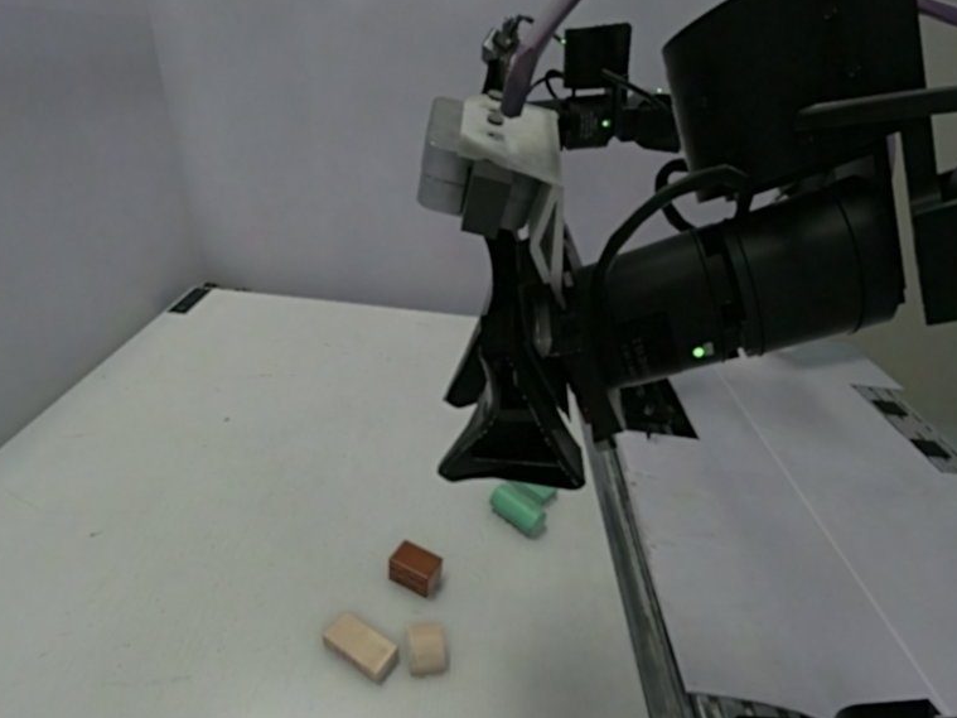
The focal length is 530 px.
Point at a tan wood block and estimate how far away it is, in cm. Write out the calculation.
Position in the image: (339, 637)
Opposite edges: (332, 624), (389, 667)
Size in the image = √((389 - 332)² + (667 - 624)²) = 71 px
Physical size ≈ 6.2 cm
Distance from the camera = focal length × physical size / size in the image = 530 × 6.2 / 71 = 46.3 cm
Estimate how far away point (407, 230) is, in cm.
100.4
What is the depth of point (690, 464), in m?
0.718
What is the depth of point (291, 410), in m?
0.730
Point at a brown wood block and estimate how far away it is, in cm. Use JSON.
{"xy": [405, 570], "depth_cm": 50.2}
